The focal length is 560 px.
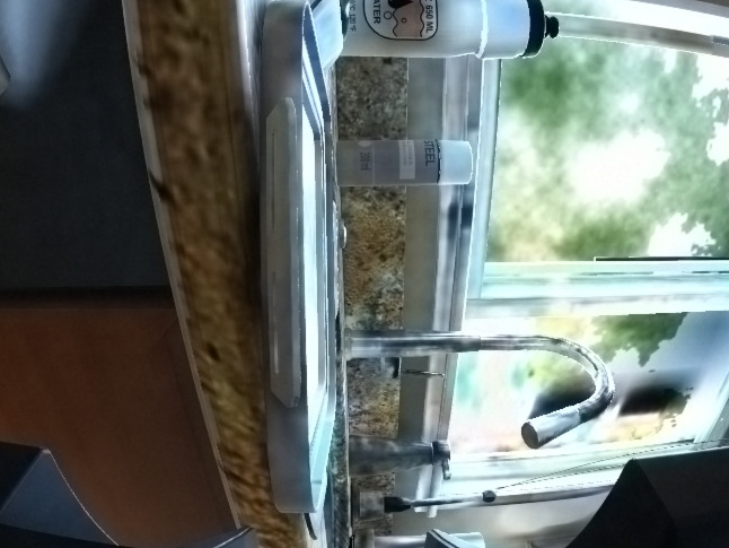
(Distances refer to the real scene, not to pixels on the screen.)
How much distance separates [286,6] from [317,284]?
17.2 cm

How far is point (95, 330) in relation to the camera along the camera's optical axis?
0.207m

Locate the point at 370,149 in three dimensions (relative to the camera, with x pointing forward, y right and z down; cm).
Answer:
(70.1, 0.8, -15.8)

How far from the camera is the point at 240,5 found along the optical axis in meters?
0.126

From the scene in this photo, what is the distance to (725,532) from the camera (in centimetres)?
4.0

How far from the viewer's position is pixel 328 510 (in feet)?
3.312

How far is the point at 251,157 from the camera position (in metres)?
0.146

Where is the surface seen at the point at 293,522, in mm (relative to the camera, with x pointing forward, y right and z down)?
(229, -30, 109)

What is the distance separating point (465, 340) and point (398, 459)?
30.9 centimetres

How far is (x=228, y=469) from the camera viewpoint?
0.205m

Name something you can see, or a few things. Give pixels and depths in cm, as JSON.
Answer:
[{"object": "cylindrical container", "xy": [418, 170], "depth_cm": 70.2}, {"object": "clear lid", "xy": [288, 257], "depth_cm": 12.6}, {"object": "white water bottle", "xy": [404, 10], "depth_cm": 48.5}, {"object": "metal soap dispenser", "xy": [366, 451], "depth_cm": 103.0}]

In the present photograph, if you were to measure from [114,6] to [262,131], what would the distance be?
75 mm

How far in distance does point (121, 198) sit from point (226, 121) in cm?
7.8

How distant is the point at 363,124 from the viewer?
2.535 ft

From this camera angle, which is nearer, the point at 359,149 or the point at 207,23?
the point at 207,23

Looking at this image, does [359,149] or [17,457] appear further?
[359,149]

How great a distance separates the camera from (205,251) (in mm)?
154

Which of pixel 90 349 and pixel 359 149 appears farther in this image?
pixel 359 149
